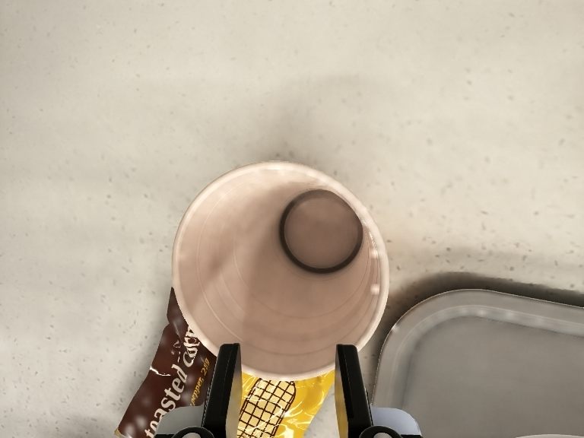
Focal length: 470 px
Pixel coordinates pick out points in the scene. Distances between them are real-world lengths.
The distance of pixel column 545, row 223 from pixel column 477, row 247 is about 40 mm.
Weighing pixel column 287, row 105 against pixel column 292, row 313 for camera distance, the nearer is pixel column 292, row 313.
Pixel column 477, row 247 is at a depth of 286 mm.
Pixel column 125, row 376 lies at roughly 351 mm from the camera.
